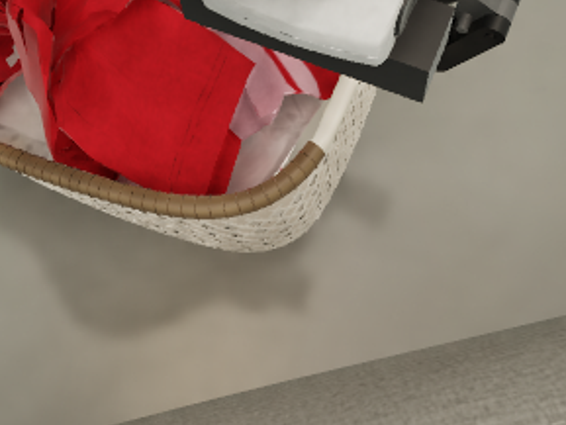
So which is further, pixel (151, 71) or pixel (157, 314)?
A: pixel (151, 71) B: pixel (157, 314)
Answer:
B: pixel (157, 314)
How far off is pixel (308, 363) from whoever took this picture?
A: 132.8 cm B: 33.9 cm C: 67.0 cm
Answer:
C: 67.0 cm
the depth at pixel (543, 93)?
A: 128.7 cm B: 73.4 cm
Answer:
B: 73.4 cm
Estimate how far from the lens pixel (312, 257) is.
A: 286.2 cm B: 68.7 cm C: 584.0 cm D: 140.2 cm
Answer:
B: 68.7 cm
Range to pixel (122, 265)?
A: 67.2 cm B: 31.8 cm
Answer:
A: 67.2 cm
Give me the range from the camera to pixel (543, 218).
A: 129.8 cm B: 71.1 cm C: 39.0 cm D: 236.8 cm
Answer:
B: 71.1 cm
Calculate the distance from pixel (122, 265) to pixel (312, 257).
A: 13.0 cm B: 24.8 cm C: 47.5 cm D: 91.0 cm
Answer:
A: 13.0 cm
